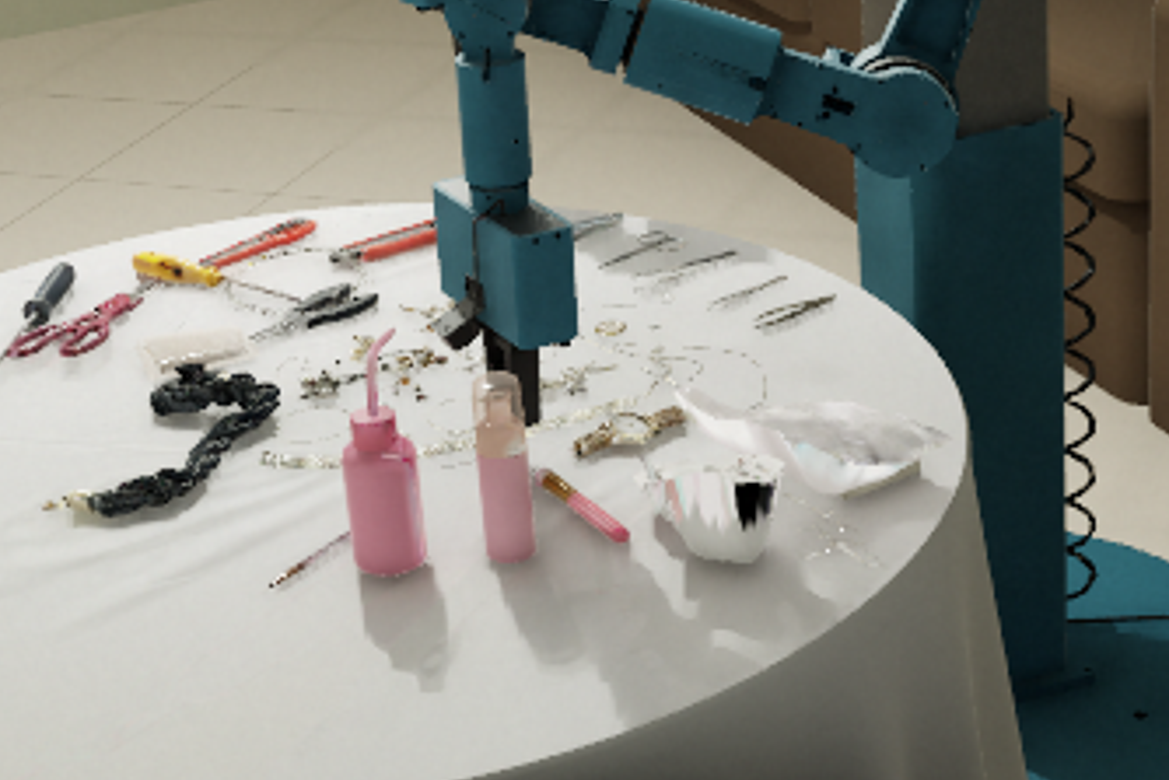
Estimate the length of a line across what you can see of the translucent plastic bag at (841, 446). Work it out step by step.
Physical span ≈ 15.3 cm
Endpoints: (707, 434), (930, 454)
Span in the image = √((930 - 707)² + (454 - 434)²) = 224 px
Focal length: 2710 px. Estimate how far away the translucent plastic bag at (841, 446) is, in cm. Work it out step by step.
Distance from the camera = focal length × physical span / span in the image = 2710 × 15.3 / 224 = 185.1 cm
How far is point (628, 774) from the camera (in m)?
1.637
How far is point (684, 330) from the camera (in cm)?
215.9
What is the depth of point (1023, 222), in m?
2.349
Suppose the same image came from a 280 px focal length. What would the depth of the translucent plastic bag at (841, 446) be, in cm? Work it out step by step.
Distance from the camera = focal length × physical span / span in the image = 280 × 15.3 / 224 = 19.1 cm
